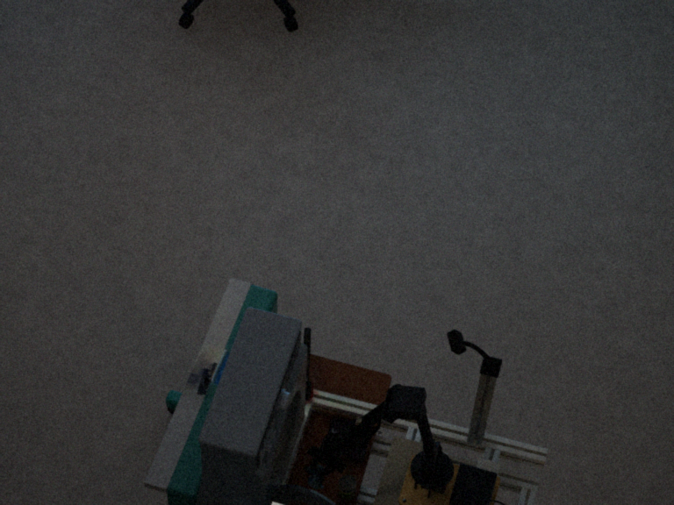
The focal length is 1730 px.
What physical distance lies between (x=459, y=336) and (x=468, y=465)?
0.352 meters

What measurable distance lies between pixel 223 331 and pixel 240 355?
21.18 inches

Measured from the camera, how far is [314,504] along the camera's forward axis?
12.711 ft

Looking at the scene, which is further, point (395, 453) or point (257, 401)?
point (395, 453)

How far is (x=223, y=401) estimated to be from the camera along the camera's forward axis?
3.832 meters

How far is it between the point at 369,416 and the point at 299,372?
19.4 cm

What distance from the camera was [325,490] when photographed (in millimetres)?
4242

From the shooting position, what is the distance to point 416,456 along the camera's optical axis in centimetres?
411.2

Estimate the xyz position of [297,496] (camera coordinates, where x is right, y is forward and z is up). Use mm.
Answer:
(-88, 3890, -550)

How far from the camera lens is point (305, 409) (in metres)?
4.324

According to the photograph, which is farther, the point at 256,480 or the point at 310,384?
the point at 310,384

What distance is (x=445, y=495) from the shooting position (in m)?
4.146

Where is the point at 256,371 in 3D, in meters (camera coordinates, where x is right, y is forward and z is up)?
(-0.180, 3.880, -0.267)

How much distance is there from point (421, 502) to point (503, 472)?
279mm

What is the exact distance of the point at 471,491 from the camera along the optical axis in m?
4.097

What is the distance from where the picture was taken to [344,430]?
4.048 meters

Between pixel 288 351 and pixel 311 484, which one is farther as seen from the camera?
pixel 311 484
